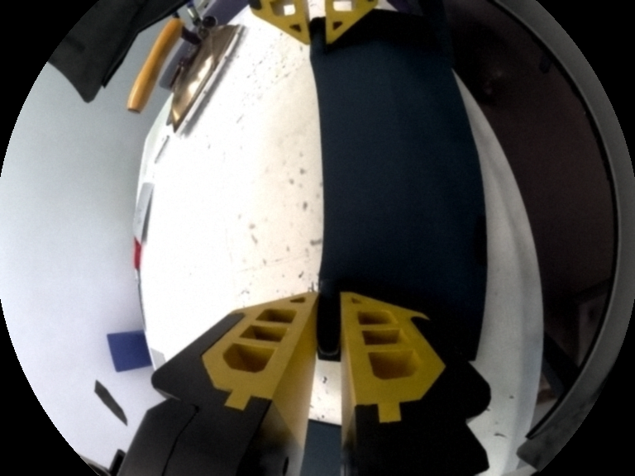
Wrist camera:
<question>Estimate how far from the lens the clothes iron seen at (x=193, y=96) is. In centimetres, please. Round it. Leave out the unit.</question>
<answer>25</answer>
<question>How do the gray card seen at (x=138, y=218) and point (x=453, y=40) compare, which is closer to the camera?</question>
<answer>gray card seen at (x=138, y=218)</answer>
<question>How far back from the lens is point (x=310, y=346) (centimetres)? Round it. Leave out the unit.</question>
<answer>7</answer>
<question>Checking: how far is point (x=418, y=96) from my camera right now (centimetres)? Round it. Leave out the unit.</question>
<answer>9</answer>
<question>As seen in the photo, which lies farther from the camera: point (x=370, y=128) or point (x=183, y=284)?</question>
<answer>point (x=183, y=284)</answer>
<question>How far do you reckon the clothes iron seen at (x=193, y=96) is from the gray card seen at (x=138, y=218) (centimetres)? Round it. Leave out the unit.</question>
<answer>36</answer>
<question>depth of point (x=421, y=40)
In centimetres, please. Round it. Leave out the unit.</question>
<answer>9</answer>
